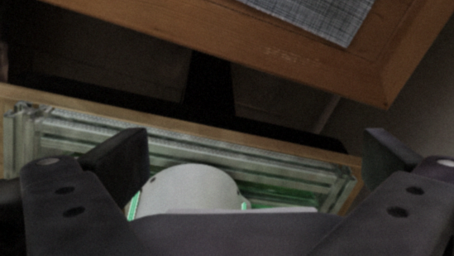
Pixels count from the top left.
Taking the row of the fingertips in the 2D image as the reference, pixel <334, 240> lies below it.
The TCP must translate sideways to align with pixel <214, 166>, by 7.1 centimeters to the left.
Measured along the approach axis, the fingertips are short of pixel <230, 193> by 27.0 centimeters.
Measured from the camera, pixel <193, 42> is 48.6 centimeters away.
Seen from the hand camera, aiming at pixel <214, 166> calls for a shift down.
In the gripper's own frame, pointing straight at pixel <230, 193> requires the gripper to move down.
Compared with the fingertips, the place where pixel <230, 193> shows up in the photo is lower.
